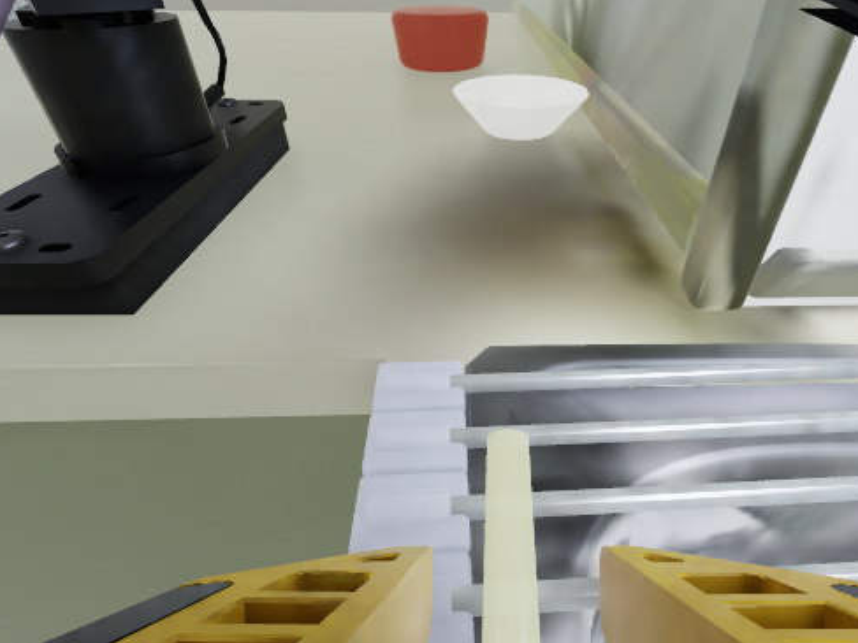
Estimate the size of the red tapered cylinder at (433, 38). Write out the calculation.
Real span ≈ 9.9 cm
Edge pixels: (396, 38), (487, 38)
Span in pixels = 487 - 396 = 91 px
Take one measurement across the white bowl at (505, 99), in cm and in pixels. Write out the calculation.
Real span ≈ 7.5 cm
Edge pixels: (466, 108), (576, 108)
Span in pixels = 576 - 466 = 110 px
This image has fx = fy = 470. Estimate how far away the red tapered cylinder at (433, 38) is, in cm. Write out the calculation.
Depth = focal length × real span / span in pixels = 470 × 9.9 / 91 = 51.1 cm
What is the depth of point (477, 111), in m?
0.32
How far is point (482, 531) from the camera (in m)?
0.11
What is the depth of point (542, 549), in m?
0.11
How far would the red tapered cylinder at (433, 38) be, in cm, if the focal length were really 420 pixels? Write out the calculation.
Depth = focal length × real span / span in pixels = 420 × 9.9 / 91 = 45.7 cm
